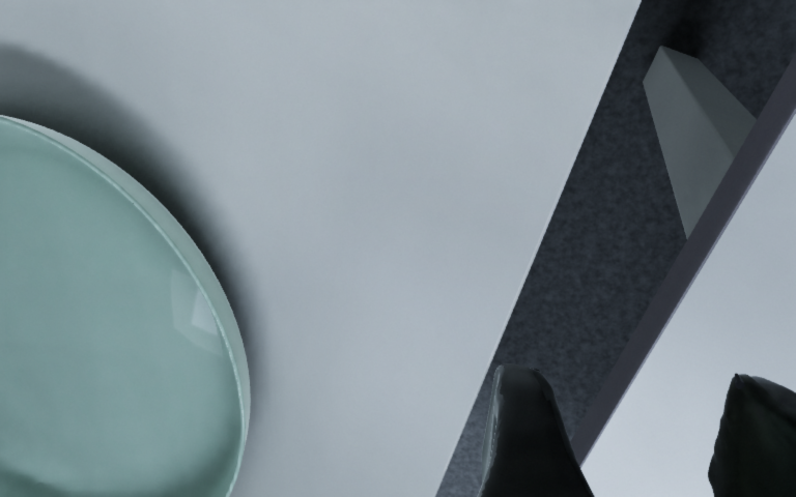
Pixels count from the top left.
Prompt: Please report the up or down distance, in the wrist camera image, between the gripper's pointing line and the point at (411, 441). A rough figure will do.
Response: 3 inches down

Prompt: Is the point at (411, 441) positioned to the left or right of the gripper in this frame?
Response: Left

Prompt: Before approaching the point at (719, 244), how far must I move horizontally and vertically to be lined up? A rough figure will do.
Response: 2 inches right, then 0 inches up

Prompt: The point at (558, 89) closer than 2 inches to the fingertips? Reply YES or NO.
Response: NO

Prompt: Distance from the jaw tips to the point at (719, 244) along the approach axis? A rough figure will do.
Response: Around 3 inches

